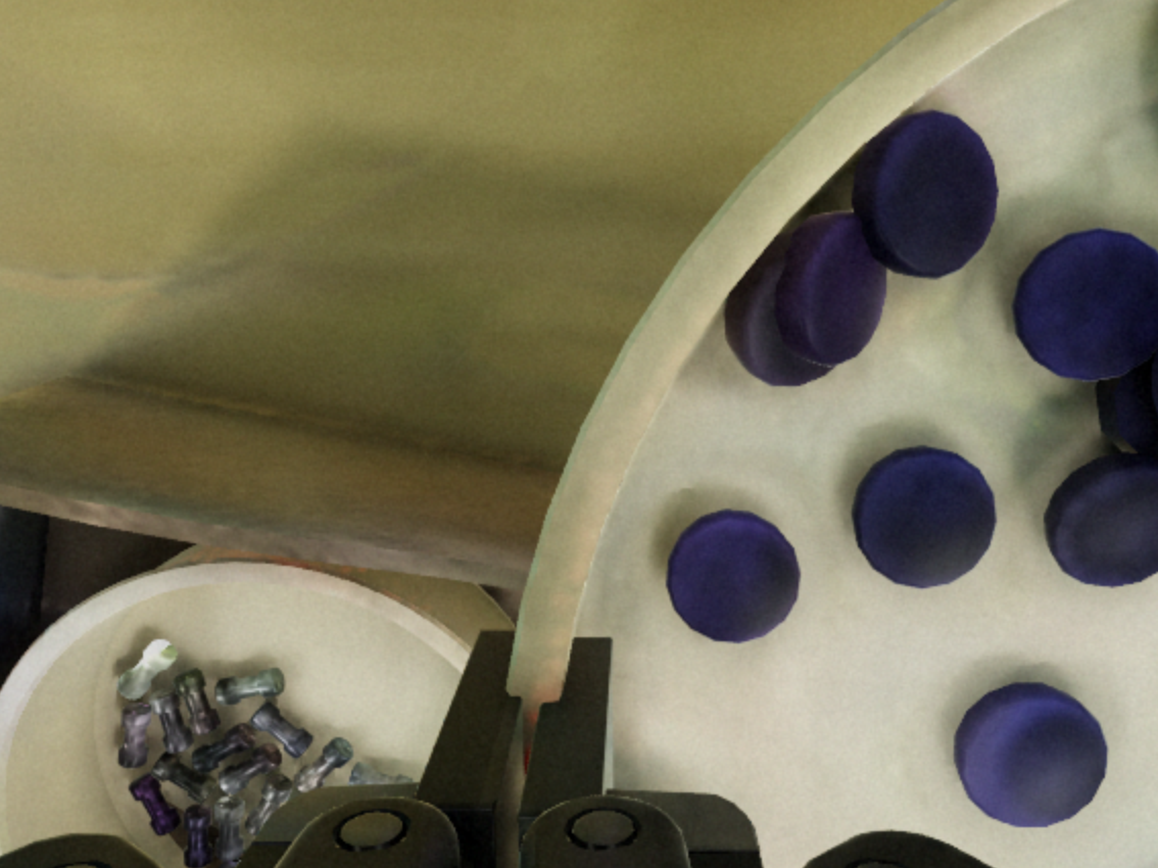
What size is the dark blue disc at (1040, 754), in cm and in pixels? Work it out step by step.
Real size ≈ 1.8 cm
Opposite edges: (953, 754), (1106, 754)
Apparent size = 1106 - 953 = 153 px
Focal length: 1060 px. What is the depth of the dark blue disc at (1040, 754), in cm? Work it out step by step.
Depth = focal length · real size / apparent size = 1060 · 1.8 / 153 = 12.5 cm
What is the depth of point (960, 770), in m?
0.127
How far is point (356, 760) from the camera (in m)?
0.264
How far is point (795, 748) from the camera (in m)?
0.130
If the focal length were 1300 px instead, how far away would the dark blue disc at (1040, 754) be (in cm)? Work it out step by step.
Depth = focal length · real size / apparent size = 1300 · 1.8 / 153 = 15.3 cm
